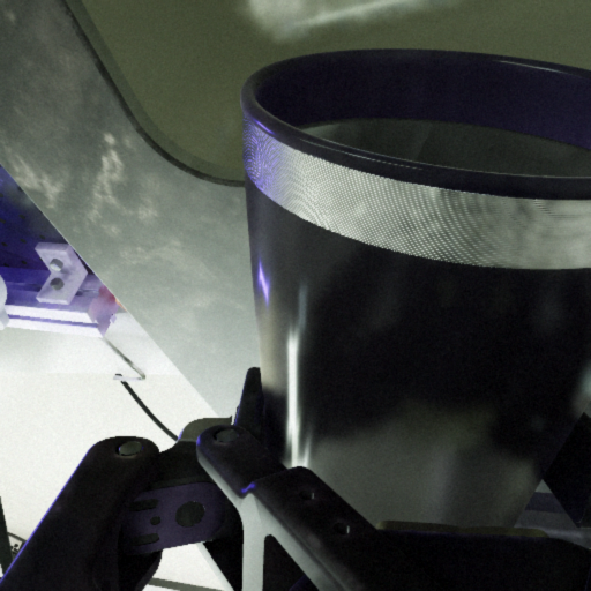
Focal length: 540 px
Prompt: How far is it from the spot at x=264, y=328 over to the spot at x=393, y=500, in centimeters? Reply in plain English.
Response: The vector from the spot at x=264, y=328 to the spot at x=393, y=500 has a length of 4.5 cm.

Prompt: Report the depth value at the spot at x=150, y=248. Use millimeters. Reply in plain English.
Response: From where the picture was taken, the spot at x=150, y=248 is about 294 mm away.

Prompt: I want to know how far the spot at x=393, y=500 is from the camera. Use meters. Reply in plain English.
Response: The spot at x=393, y=500 sits 0.113 m from the camera.

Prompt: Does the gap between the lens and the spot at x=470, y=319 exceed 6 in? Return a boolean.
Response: false

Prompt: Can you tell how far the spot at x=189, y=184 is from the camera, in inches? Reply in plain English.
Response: From the lens, the spot at x=189, y=184 is about 9.9 in away.

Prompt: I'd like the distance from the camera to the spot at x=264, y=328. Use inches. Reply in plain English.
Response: The distance from the camera to the spot at x=264, y=328 is 4.5 in.

